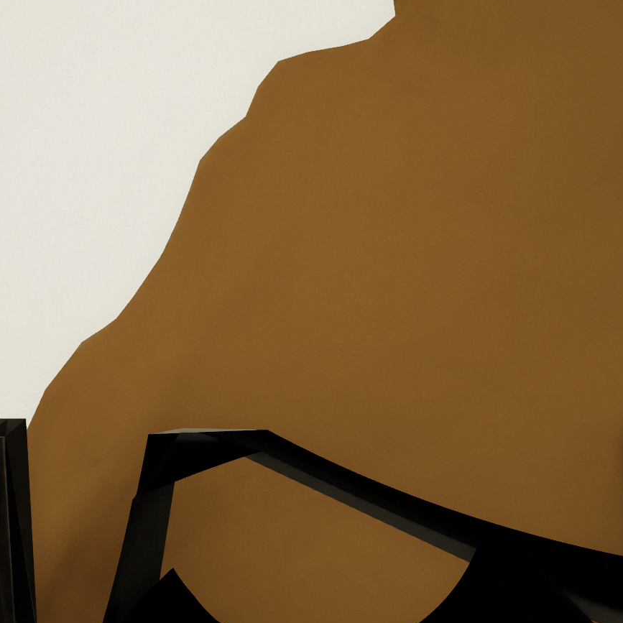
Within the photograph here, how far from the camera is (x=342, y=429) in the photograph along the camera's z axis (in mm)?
106

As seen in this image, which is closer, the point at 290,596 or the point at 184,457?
the point at 184,457

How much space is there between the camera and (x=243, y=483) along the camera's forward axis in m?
0.108

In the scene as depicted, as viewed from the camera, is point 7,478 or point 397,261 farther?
point 397,261

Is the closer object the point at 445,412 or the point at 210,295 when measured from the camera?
the point at 445,412

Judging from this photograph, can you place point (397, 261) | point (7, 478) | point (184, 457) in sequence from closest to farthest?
point (184, 457)
point (7, 478)
point (397, 261)

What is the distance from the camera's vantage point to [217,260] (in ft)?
0.421

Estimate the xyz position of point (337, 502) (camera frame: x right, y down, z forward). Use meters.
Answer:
(0.003, 0.024, 0.103)

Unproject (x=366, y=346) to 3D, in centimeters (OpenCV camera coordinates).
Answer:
(0.7, 0.5, 11.0)

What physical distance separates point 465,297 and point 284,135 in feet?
0.146

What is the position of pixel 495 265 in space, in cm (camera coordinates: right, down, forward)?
(2.6, -0.6, 11.2)

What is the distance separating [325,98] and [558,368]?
0.061m

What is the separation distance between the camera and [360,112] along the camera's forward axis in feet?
0.423

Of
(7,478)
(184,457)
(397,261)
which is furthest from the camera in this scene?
(397,261)

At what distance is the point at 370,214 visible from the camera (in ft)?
0.397

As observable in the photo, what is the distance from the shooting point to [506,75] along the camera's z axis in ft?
0.396

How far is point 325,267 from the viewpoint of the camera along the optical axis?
11.8 cm

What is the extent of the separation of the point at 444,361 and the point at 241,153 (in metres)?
0.055

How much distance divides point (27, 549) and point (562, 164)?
0.286ft

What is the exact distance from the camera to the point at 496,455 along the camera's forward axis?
0.326 feet

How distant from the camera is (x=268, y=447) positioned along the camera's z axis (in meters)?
0.018

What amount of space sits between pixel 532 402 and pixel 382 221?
0.036m

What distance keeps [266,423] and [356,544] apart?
21 mm
